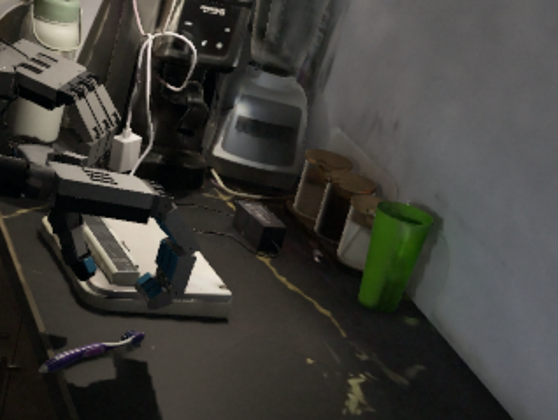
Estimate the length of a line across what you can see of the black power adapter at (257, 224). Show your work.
Actual size ≈ 5.8 cm
Edges: (244, 238), (270, 212)
Size in pixels = √((270 - 244)² + (238 - 212)²) = 37 px
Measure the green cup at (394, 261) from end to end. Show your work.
Actual size ≈ 16.6 cm
Edges: (384, 312), (406, 203)
Size in pixels = √((406 - 384)² + (312 - 203)²) = 111 px
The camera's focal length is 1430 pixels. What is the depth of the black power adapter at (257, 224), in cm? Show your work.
Distance from the camera = focal length · actual size / size in pixels = 1430 · 5.8 / 37 = 224.2 cm
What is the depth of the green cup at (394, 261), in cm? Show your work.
Distance from the camera = focal length · actual size / size in pixels = 1430 · 16.6 / 111 = 213.9 cm
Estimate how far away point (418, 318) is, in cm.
215.0
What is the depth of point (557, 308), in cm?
184.1
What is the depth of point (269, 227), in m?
2.216
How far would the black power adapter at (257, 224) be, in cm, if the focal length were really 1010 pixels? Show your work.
Distance from the camera = focal length · actual size / size in pixels = 1010 · 5.8 / 37 = 158.3 cm
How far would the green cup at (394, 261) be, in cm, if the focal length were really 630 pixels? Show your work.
Distance from the camera = focal length · actual size / size in pixels = 630 · 16.6 / 111 = 94.2 cm
